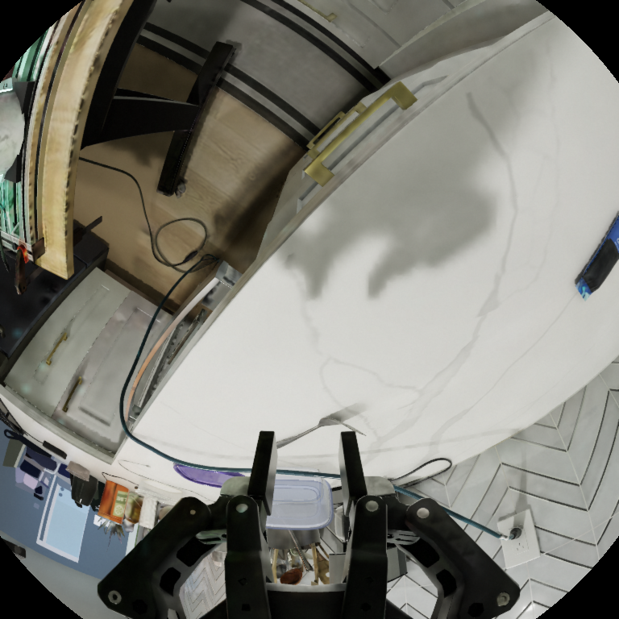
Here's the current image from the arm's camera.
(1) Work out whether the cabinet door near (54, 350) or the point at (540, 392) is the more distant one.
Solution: That's the cabinet door near (54, 350).
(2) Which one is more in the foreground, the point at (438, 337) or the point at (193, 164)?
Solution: I'd say the point at (438, 337).
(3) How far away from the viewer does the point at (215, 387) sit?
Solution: About 0.253 meters.
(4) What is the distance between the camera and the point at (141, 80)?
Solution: Roughly 0.615 meters from the viewpoint.
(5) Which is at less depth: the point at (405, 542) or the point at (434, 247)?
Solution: The point at (405, 542).
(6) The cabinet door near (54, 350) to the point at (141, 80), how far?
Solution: ~1.102 meters
